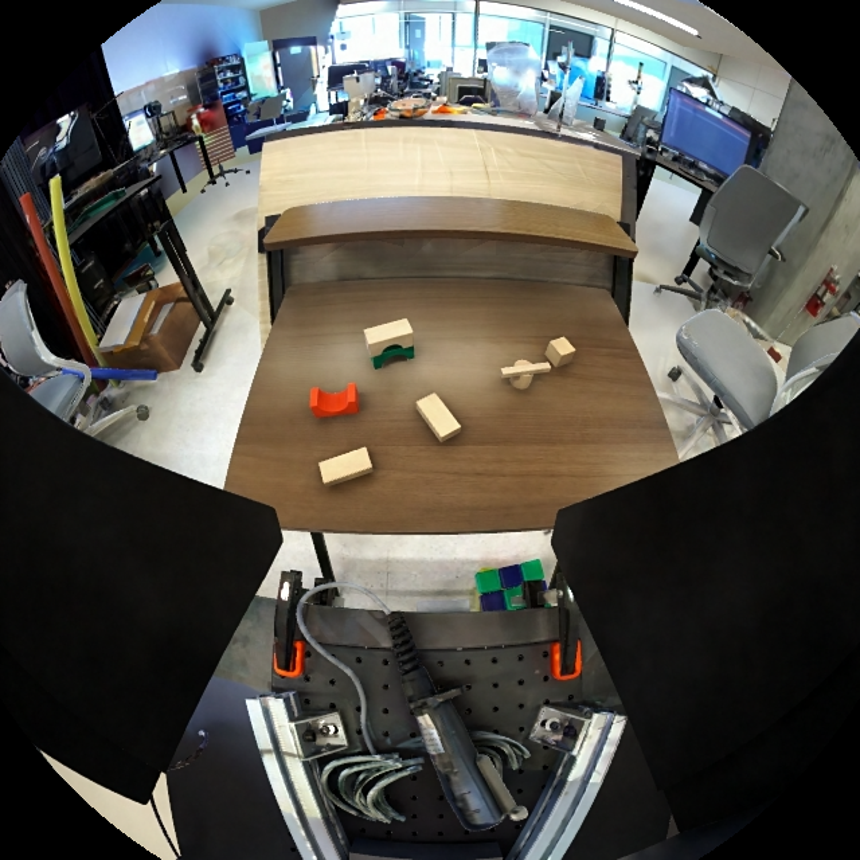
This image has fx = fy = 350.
Q: How far is the wood rectangular block seen at <355, 468> from my fingertips?
A: 12.6 inches.
Q: the red arch block seen at <323, 402> less than 25 inches from the end effector fingertips
(yes/no)
A: Yes.
Q: Checking alignment with the surface at <264, 671>: does the arm go left or right?
A: Left.
Q: How much lateral travel brings the tool tip in line with the surface at <336, 601>?
A: Left 5.1 inches.
